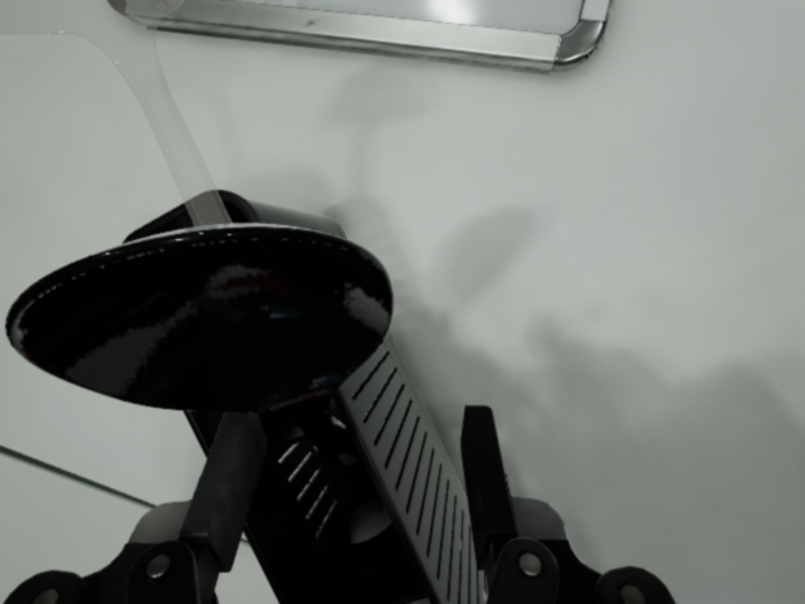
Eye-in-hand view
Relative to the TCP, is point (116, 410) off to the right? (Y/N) N.
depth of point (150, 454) ~31.7 centimeters.
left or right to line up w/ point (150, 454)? Left.
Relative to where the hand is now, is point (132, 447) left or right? Left.
